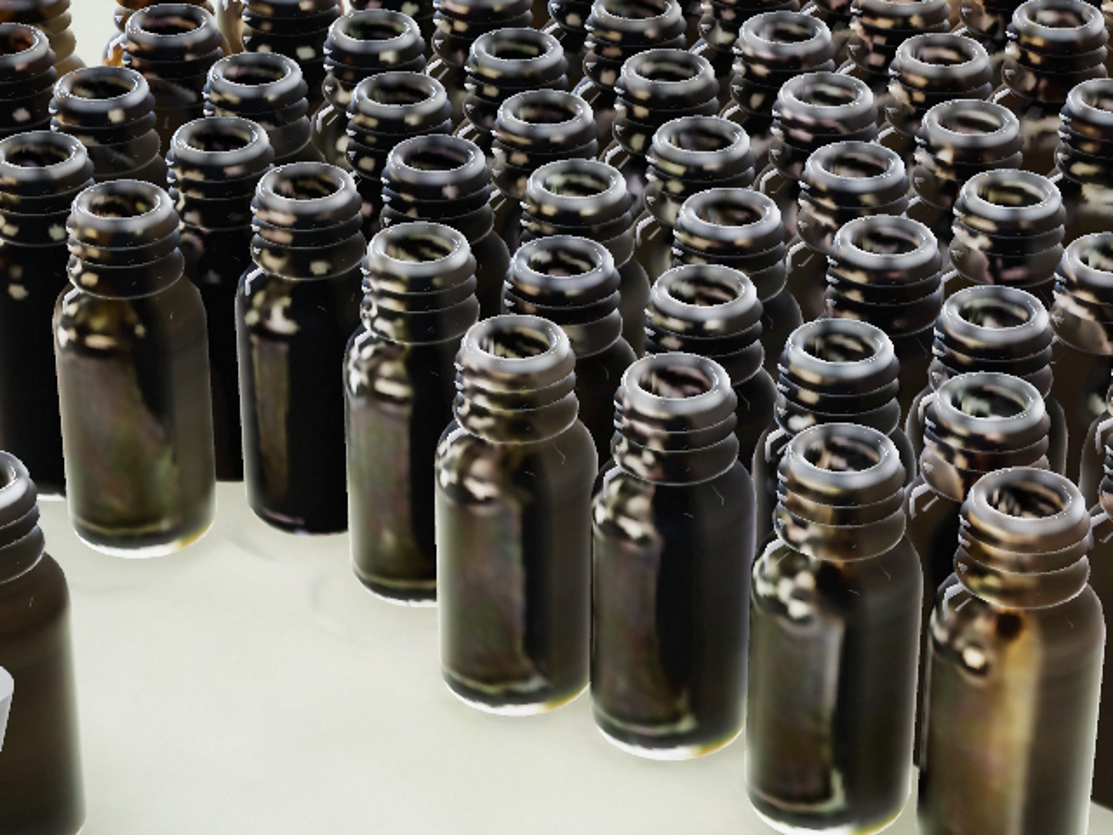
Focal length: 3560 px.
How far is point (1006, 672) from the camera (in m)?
0.471
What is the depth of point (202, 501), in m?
0.565
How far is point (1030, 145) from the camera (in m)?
0.604
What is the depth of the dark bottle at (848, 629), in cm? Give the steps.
Physical size ~ 2.3 cm
Edge pixels: (749, 626), (919, 632)
Apparent size = sqrt((919 - 749)**2 + (632 - 626)**2) = 170 px
Depth = focal length * physical size / apparent size = 3560 * 2.3 / 170 = 48.2 cm
